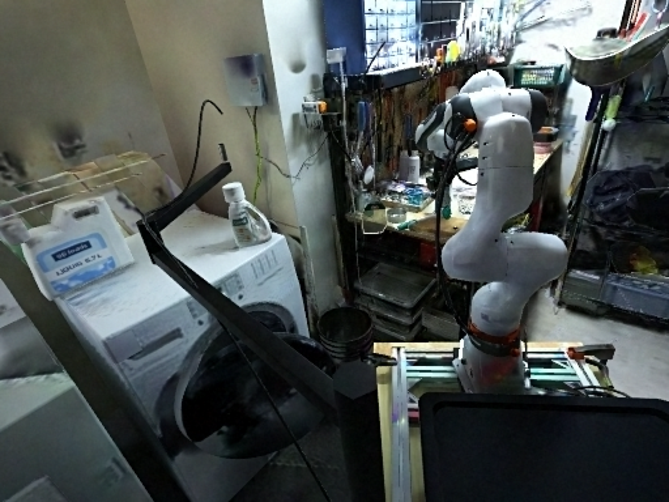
Which lies at a shorter distance from the camera: the large white jug at (50, 250) or the hanging brush at (367, 178)? large white jug
Who is nearer to the camera, the small detergent bottle at (255, 235) or point (663, 247)? small detergent bottle at (255, 235)
Along the viewing direction, how far away is the hanging pentagonal packaging at (378, 216), in m? 1.52
Distance of the large white jug at (50, 250) relative to the hanging brush at (367, 178), in m? 1.10
What's the camera depth reading for point (226, 258), in m? 1.30
